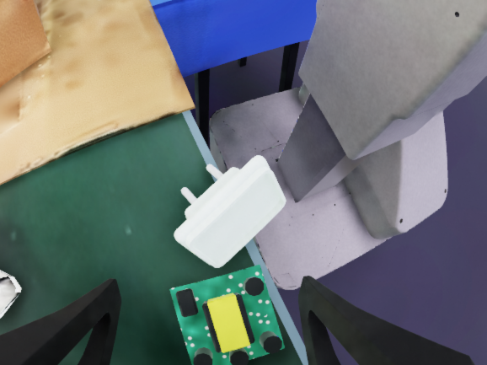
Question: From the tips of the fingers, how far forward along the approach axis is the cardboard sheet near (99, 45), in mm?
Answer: 126 millimeters

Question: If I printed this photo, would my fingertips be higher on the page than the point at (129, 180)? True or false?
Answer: false

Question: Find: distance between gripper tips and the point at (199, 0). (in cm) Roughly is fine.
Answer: 38 centimeters

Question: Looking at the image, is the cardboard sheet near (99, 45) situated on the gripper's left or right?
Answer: left

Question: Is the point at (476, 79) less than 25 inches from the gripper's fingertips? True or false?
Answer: true

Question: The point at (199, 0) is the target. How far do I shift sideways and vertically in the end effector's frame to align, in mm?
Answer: 21 millimeters left, 190 millimeters up

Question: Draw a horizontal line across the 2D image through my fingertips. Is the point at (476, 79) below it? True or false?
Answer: false

